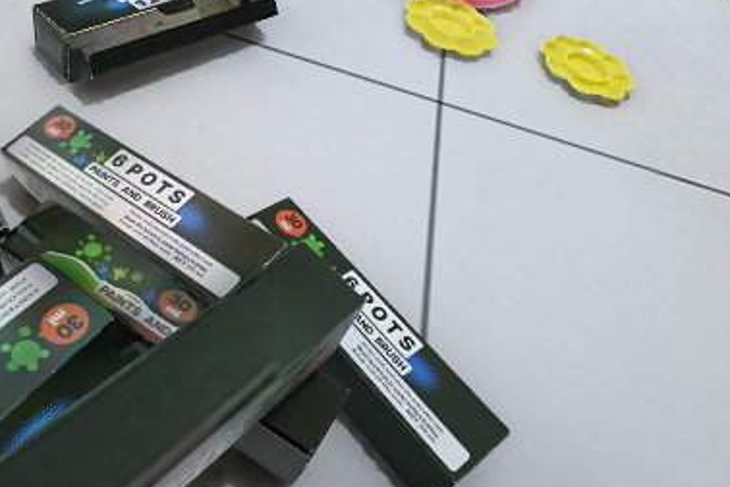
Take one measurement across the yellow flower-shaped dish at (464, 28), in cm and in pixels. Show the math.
Real size ≈ 7.9 cm
Endpoints: (407, 13), (496, 37)
Size in the image = √((496 - 407)² + (37 - 13)²) = 92 px
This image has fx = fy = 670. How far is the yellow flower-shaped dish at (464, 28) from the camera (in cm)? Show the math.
Depth = focal length · real size / size in the image = 670 · 7.9 / 92 = 57.5 cm
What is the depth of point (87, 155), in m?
0.341
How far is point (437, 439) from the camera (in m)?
0.294
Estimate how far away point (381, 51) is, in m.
0.534
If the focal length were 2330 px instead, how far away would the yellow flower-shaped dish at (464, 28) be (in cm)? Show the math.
Depth = focal length · real size / size in the image = 2330 · 7.9 / 92 = 200.1 cm
